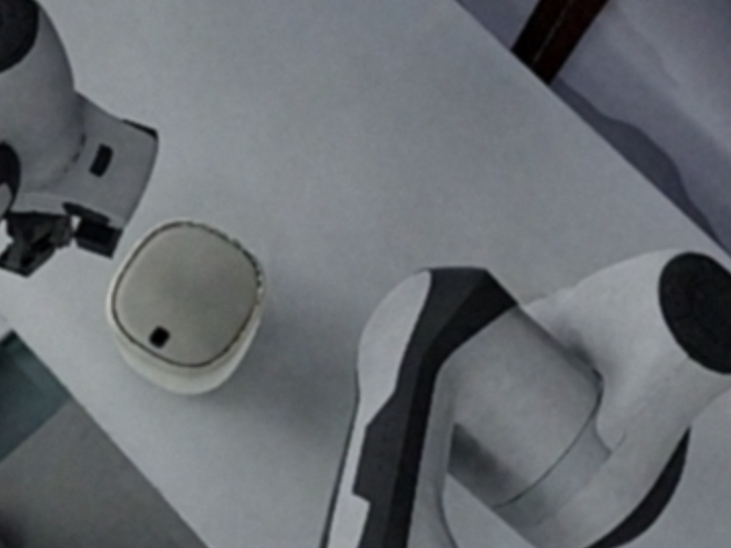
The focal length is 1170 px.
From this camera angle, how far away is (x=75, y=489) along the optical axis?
1.819 meters

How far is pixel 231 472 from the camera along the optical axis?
1.118 metres

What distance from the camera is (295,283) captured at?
118.2 cm

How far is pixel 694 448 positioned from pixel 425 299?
2.201ft

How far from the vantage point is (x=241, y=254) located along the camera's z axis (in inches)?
41.19

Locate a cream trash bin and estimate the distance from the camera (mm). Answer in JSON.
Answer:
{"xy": [192, 318], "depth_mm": 1019}

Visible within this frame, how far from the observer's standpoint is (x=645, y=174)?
1726 millimetres

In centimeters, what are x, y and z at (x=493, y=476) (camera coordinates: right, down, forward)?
(6.6, 10.6, 62.1)

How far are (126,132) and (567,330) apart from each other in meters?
0.306

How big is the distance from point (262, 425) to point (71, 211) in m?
0.444

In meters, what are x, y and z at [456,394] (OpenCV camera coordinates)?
(0.044, 0.060, 0.586)

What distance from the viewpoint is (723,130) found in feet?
4.979

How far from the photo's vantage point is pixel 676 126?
1598 mm

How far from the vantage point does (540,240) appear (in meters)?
1.237

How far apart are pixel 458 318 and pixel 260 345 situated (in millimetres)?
578
